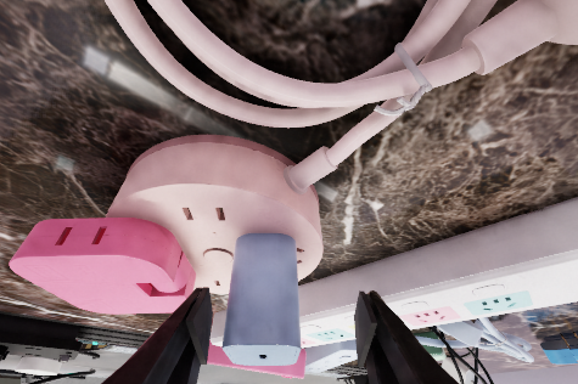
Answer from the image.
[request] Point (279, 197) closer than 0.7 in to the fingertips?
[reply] No
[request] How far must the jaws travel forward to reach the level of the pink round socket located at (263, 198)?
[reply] 1.6 cm
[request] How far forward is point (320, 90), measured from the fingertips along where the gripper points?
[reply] 1.9 cm
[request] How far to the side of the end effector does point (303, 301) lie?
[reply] Right by 1.6 cm
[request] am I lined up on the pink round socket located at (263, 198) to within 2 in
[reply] Yes
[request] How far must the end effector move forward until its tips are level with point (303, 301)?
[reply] 6.6 cm
